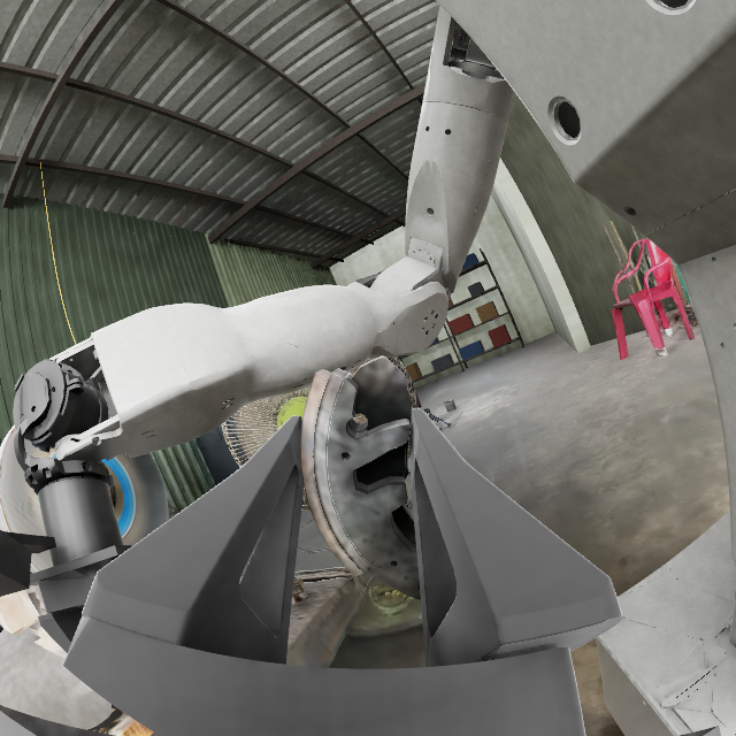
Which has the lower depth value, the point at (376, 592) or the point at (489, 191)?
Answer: point at (489, 191)
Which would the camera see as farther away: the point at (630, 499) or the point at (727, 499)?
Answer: point at (630, 499)
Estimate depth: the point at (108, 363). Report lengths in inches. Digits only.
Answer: 9.4
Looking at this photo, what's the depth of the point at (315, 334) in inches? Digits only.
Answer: 13.7
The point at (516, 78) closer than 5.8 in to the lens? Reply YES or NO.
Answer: NO
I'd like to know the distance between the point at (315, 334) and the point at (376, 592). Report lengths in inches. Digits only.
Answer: 33.5
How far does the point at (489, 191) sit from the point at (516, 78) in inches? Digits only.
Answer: 9.8
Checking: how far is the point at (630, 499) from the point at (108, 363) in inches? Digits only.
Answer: 47.6
